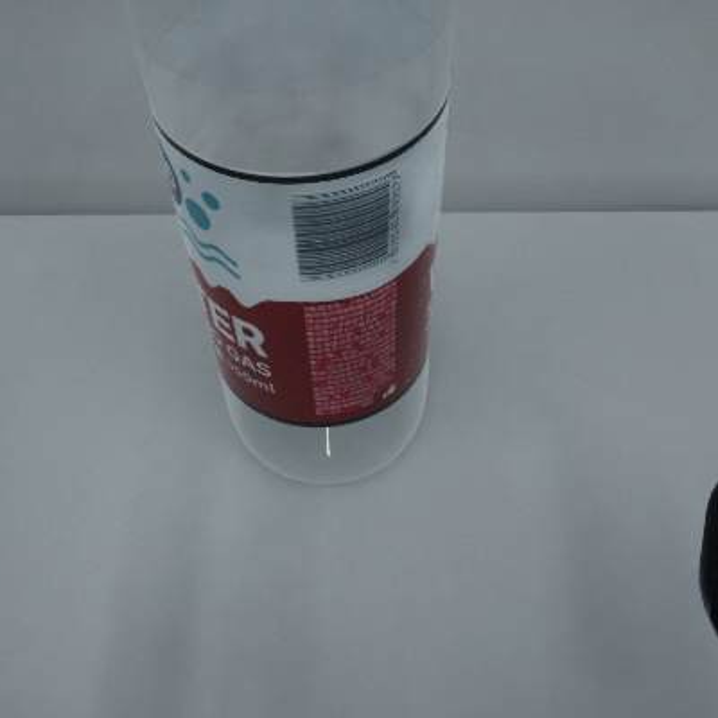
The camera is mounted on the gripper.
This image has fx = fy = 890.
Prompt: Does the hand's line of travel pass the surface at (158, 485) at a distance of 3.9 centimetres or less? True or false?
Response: False.

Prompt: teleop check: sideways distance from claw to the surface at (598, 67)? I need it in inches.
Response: right by 4

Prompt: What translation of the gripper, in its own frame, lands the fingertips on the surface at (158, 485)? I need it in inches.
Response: left by 2; down by 3; forward by 5

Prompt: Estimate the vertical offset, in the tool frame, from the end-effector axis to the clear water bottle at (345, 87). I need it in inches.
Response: up by 2

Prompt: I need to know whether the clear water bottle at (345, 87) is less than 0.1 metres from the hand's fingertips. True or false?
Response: True.

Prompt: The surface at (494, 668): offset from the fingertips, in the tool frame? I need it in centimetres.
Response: right by 4; down by 10; forward by 8

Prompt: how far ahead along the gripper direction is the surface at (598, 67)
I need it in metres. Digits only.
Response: 0.22

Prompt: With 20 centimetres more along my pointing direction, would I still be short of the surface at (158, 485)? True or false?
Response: False.

